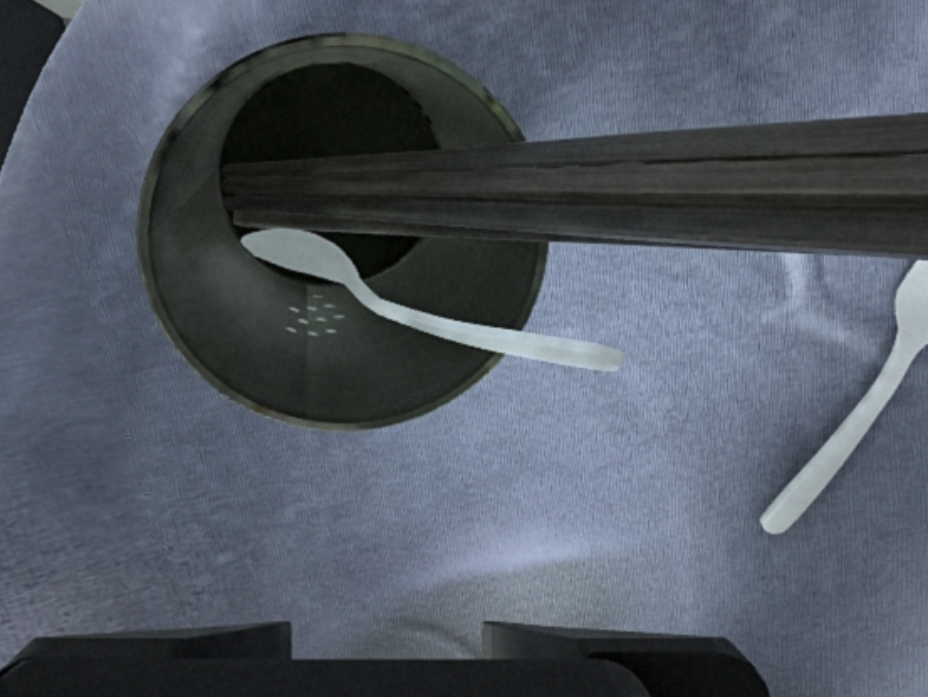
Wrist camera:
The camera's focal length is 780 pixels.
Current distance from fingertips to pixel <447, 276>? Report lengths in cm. 10.9 centimeters
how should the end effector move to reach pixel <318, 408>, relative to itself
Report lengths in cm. left 1.6 centimeters; up 4.6 centimeters; forward 2.6 centimeters
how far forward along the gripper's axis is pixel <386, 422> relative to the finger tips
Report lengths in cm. 2.3 centimeters
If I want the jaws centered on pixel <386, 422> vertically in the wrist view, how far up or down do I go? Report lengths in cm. up 4.3 centimeters
